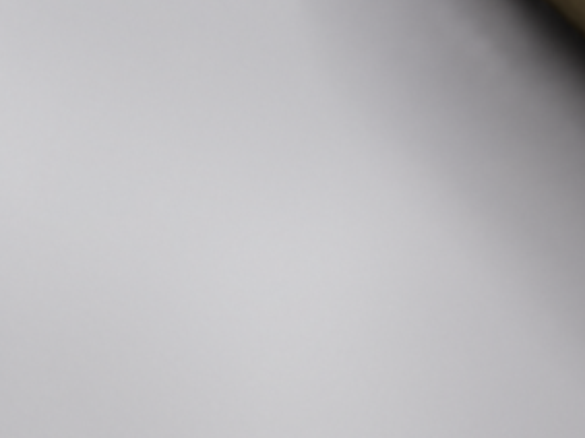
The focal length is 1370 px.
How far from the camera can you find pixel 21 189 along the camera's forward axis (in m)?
0.179

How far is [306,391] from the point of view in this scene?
0.167m

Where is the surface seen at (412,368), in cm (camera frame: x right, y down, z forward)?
(1.4, 1.8, 16.9)

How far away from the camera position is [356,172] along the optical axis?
0.597 feet

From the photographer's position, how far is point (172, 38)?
0.191 metres

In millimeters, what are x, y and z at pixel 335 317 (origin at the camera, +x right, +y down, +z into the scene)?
(5, 12, 172)

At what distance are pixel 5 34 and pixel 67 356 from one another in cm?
5.0

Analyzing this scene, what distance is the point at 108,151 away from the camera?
0.182 metres

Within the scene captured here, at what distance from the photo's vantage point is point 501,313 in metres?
0.173

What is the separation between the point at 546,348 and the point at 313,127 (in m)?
0.042

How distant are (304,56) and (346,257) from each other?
3.1 cm

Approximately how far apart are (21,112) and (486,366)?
7.0 centimetres

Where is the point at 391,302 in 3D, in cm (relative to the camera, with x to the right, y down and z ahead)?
(1.2, 1.0, 17.3)

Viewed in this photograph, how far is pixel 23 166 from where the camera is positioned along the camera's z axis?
0.181 metres

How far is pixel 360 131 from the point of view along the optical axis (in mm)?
185

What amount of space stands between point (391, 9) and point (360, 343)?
52mm

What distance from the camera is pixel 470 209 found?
180 millimetres

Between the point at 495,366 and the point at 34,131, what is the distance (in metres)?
0.068
